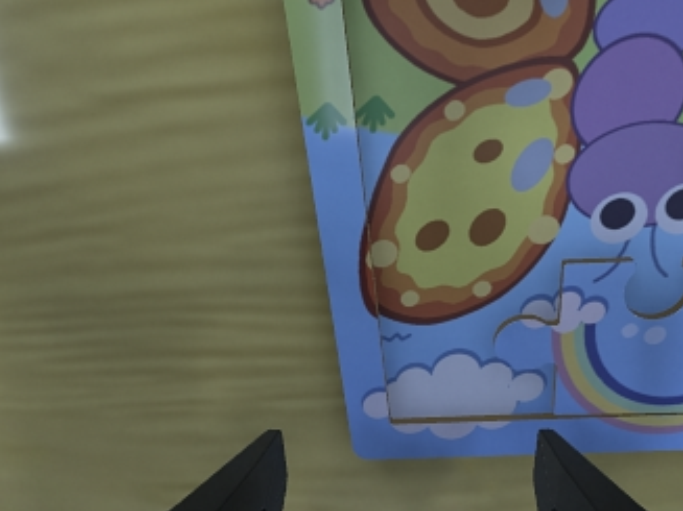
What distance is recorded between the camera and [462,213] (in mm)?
113

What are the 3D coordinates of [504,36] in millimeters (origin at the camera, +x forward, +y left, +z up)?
(97, -32, 42)

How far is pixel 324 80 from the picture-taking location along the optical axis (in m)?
0.104

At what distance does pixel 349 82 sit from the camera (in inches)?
4.07

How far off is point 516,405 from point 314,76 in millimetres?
93

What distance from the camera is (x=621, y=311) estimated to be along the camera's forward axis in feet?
0.371

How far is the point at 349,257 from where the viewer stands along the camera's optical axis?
11.9cm

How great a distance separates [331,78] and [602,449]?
11.3 cm

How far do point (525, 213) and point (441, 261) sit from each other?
21 millimetres

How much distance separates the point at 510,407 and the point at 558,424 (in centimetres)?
1.3

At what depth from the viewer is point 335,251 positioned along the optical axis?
11.9 centimetres

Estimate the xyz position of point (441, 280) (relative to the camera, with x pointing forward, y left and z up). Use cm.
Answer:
(12.0, -2.4, -0.6)

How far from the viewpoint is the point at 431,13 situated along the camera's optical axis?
98 millimetres

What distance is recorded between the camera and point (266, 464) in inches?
3.93

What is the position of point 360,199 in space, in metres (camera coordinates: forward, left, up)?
(0.113, -0.005, 0.012)

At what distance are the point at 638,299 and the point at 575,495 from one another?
0.055 metres

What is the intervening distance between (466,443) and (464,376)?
0.020 m

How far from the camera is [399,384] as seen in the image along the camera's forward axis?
0.134 m
